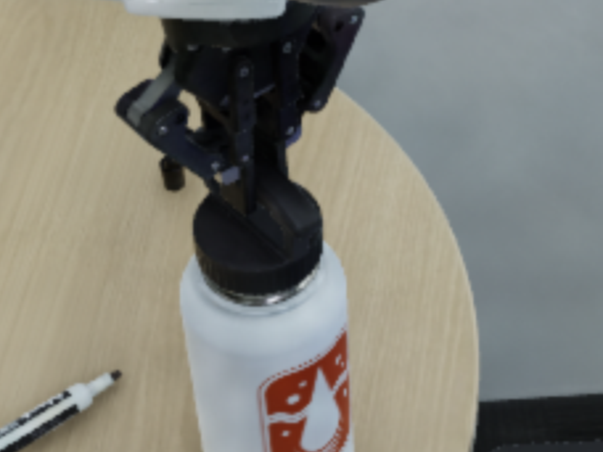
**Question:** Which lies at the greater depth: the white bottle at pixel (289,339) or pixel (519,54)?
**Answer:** Pixel (519,54).

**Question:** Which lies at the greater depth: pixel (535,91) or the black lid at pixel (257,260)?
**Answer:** Pixel (535,91).

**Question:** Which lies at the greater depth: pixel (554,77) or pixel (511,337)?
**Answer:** Pixel (511,337).

